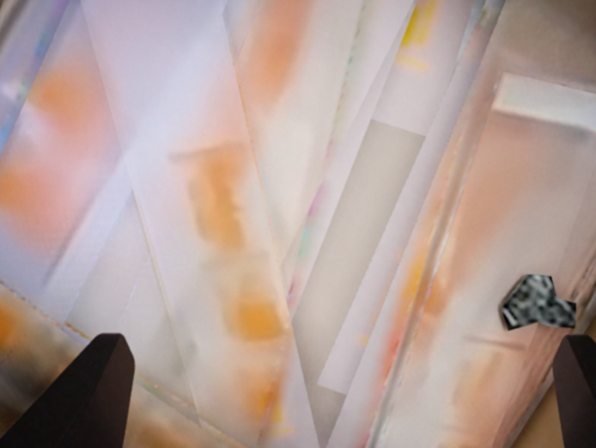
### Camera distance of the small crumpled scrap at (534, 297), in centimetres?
21.3 centimetres.

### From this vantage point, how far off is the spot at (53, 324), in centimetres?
Depth: 23.0 centimetres.

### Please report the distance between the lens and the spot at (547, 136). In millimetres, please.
I'd say 205 millimetres.

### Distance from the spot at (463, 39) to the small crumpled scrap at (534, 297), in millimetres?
It comes to 100 millimetres.

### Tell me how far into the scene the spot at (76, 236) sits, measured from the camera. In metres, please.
I'd estimate 0.223 metres.

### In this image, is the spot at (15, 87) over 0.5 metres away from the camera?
no

